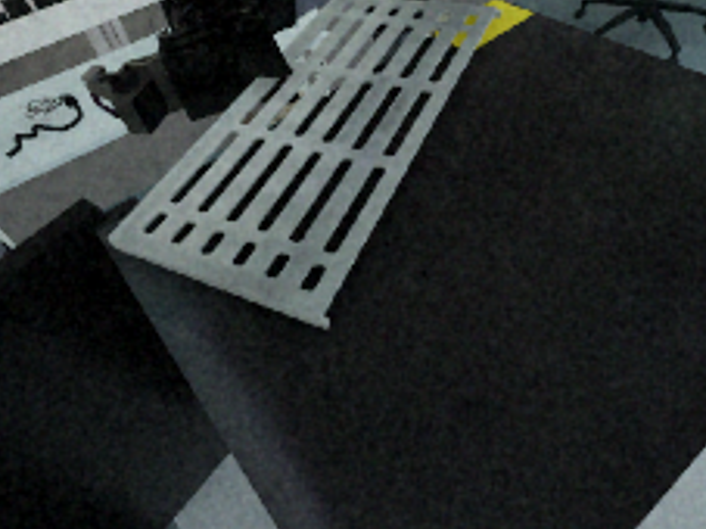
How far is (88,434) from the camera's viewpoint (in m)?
0.474

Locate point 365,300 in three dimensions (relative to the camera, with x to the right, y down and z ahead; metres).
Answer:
(0.006, 0.020, 0.302)

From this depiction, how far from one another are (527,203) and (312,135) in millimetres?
165

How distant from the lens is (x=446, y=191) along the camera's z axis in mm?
347

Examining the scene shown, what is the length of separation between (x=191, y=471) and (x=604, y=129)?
0.609m

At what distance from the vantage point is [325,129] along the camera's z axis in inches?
15.24

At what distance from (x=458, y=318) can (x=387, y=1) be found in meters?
0.364

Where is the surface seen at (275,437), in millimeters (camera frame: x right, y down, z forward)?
(-40, 86, 259)

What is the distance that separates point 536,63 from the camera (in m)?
0.422

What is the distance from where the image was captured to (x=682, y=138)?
13.92 inches

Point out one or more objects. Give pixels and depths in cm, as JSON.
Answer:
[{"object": "small black fridge", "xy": [57, 443], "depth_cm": 44.7}, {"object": "white slotted shelf", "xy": [253, 287], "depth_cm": 30.3}]

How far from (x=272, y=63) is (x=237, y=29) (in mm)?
57

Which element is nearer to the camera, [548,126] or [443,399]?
[443,399]

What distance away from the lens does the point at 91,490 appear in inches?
20.28

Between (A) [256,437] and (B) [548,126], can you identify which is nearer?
(A) [256,437]

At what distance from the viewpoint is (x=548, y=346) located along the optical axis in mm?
274

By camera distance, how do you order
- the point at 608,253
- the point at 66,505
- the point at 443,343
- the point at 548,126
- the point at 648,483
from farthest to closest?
the point at 66,505
the point at 548,126
the point at 608,253
the point at 443,343
the point at 648,483

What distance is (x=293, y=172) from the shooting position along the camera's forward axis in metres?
0.361
